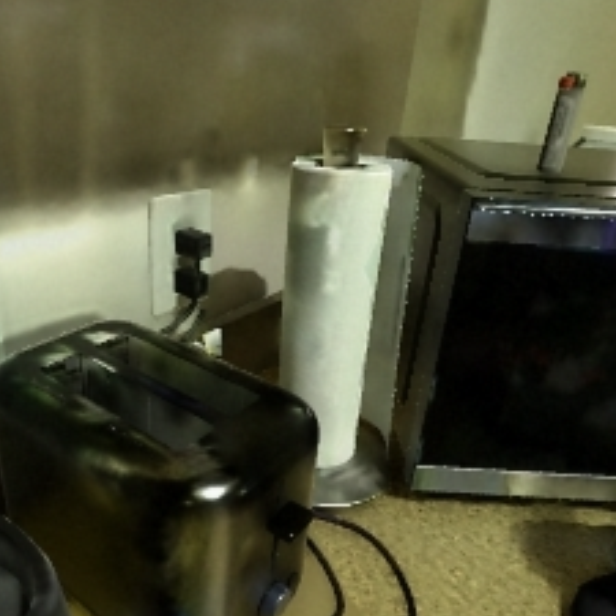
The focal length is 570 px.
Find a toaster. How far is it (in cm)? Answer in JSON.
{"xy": [151, 455], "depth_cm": 32.7}
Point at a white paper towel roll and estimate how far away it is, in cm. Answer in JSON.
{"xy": [321, 362], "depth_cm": 50.0}
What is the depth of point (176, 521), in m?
0.307
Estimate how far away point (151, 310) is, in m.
0.572
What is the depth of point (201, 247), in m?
0.555
